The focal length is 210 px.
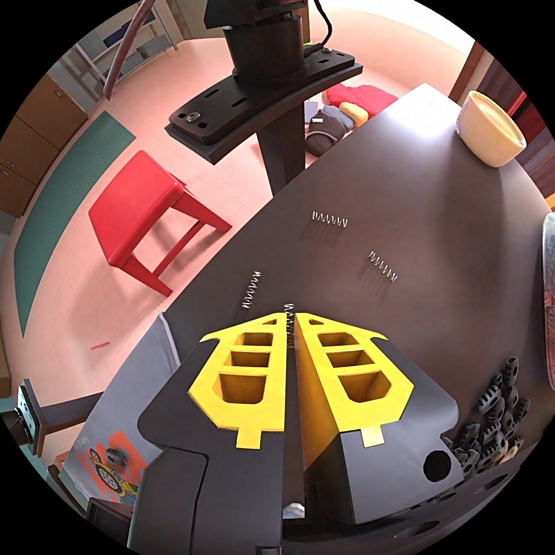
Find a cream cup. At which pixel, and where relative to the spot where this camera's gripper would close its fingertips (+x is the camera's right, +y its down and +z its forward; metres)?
(473,144), offset (0.162, -0.133, 0.009)

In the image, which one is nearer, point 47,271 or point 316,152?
point 316,152

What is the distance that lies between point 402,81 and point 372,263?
4.701 ft

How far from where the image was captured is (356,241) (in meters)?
0.110

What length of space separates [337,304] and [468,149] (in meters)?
0.191

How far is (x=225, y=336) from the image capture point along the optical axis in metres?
0.062

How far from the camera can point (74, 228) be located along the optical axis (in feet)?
2.455

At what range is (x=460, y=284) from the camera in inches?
3.83

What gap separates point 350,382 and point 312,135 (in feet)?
2.450

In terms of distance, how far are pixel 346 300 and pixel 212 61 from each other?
182.1 centimetres

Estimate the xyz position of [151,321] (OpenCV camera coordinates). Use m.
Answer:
(-0.406, 0.144, 0.597)

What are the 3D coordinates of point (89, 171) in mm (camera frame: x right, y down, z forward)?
(-1137, -639, 816)

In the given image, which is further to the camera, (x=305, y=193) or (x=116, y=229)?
(x=116, y=229)

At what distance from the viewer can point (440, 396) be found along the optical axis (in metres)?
0.029

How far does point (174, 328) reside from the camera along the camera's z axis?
0.112 metres

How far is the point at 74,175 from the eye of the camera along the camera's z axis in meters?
0.854

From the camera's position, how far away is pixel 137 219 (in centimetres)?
37.1

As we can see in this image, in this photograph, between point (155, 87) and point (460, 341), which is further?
point (155, 87)

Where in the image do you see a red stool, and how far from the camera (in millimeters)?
(132, 212), 377 millimeters
